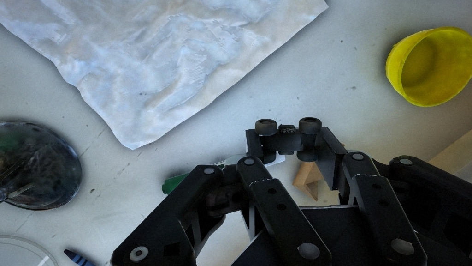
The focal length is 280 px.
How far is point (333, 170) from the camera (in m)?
0.140
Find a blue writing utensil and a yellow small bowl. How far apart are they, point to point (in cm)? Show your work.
Blue writing utensil: pixel (76, 260), depth ≈ 30.3 cm
Yellow small bowl: pixel (417, 63), depth ≈ 24.5 cm
Offset across the image ≈ 38.8 cm
Depth offset = 30.3 − 24.5 = 5.8 cm
Total distance = √(offset across the image² + depth offset²) = √(38.8² + 5.8²) = 39.2 cm
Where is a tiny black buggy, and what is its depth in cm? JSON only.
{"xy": [284, 139], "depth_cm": 16.2}
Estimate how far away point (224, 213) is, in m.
0.125
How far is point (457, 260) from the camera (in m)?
0.079
